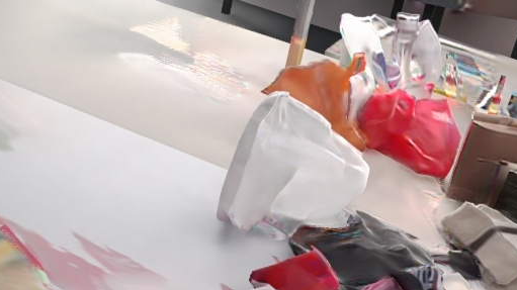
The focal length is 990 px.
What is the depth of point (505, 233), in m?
2.063
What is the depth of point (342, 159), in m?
1.881
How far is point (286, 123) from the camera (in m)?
1.902
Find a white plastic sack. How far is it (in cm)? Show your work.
Position in the image: (263, 172)
Edges: (235, 150), (354, 197)
Apparent size = √((354 − 235)² + (197 − 150)²) = 128 px
Physical size ≈ 25.4 cm
Distance from the camera = focal length × physical size / apparent size = 990 × 25.4 / 128 = 196.5 cm
